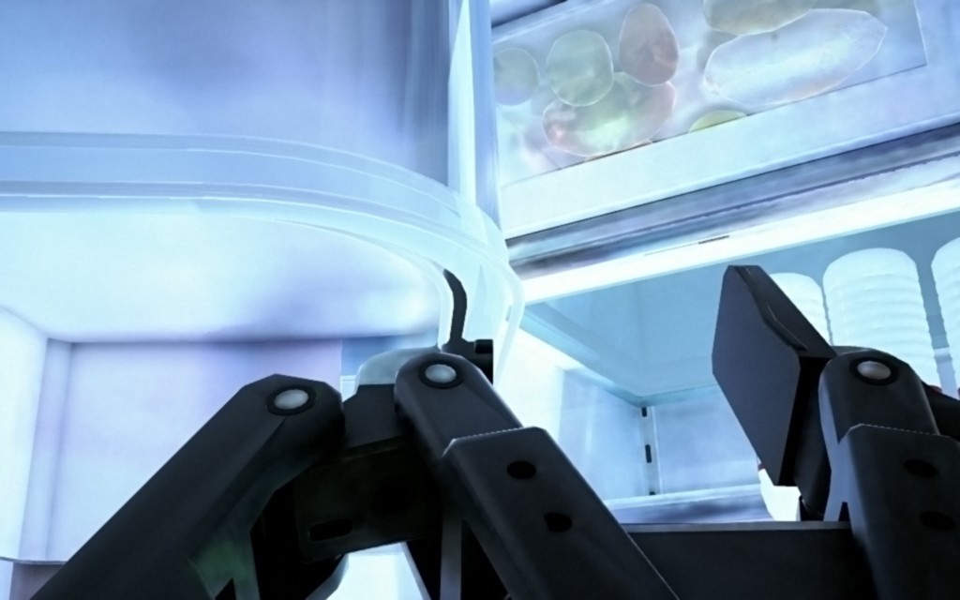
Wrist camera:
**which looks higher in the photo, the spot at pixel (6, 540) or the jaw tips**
the jaw tips

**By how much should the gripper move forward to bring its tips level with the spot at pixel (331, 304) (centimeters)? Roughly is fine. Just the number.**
21

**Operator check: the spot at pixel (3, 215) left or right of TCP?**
left

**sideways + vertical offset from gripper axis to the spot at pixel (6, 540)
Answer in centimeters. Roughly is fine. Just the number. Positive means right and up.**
(-20, -17)

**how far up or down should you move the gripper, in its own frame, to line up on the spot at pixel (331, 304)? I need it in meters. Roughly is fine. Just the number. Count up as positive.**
-0.09

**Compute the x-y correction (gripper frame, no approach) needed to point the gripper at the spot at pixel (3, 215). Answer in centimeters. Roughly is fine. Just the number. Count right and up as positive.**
(-17, -3)

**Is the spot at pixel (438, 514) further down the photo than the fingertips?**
yes

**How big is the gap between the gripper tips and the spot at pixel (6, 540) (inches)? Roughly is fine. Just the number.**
12

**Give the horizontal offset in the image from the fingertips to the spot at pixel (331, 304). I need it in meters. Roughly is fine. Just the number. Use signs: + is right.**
-0.07

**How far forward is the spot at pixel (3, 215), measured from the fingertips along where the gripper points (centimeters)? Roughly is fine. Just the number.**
14

